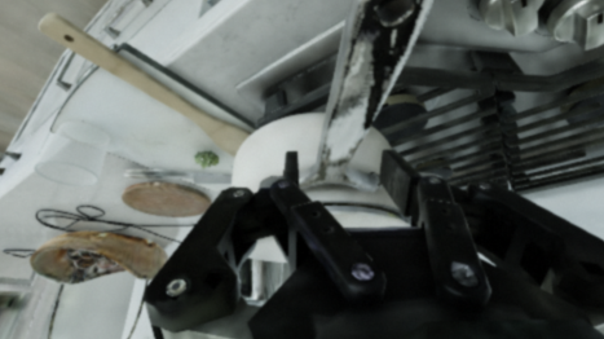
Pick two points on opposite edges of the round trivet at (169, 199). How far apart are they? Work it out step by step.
Actual span ≈ 18.2 cm
Opposite edges: (121, 199), (210, 199)
Apparent span = 210 − 121 = 89 px
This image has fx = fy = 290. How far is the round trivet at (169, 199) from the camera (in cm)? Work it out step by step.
Distance = focal length × actual span ÷ apparent span = 290 × 18.2 ÷ 89 = 59.3 cm
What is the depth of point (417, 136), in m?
0.36
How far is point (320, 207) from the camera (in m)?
0.10
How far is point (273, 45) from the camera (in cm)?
29.7
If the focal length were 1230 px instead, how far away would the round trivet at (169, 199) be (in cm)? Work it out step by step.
Distance = focal length × actual span ÷ apparent span = 1230 × 18.2 ÷ 89 = 251.5 cm
